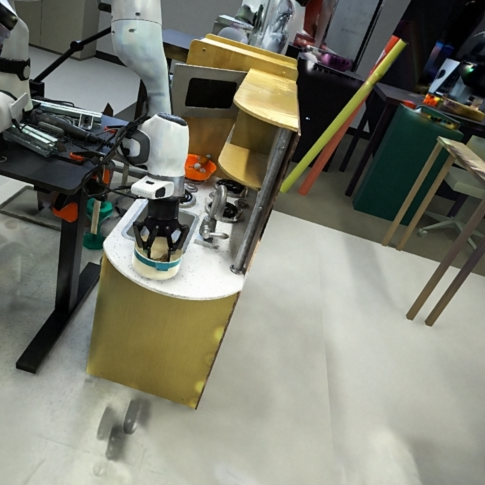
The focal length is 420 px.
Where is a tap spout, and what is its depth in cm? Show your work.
Position in the image: (217, 199)
Endpoints: (214, 217), (224, 185)
Span in pixels = √((224 − 214)² + (217 − 185)²) = 34 px
Real span ≈ 9.0 cm
Distance from the camera = focal length × real span ÷ span in pixels = 420 × 9.0 ÷ 34 = 111.2 cm
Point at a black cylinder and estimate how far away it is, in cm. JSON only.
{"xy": [52, 127], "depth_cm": 120.8}
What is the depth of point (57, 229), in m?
2.07
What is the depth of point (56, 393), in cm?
135.1
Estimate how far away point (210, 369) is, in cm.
131.7
